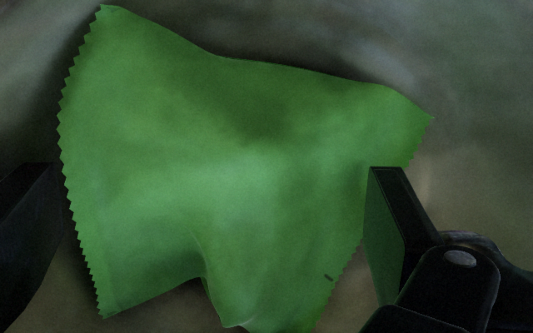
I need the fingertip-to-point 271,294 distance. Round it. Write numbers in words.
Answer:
Four centimetres.
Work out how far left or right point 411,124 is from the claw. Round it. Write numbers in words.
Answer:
Five centimetres right.
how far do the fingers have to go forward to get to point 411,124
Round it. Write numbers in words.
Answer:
Two centimetres.
